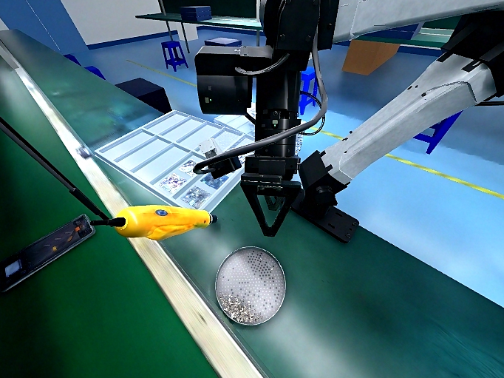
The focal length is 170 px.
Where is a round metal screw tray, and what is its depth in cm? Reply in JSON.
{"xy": [248, 279], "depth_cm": 33.1}
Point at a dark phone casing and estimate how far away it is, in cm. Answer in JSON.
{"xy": [55, 241], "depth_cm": 40.9}
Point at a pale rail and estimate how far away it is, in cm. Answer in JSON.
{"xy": [217, 351], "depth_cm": 27.2}
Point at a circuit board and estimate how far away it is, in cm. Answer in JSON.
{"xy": [194, 193], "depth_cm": 48.2}
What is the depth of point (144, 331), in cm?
29.9
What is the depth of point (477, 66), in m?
0.187
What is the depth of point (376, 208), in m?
1.401
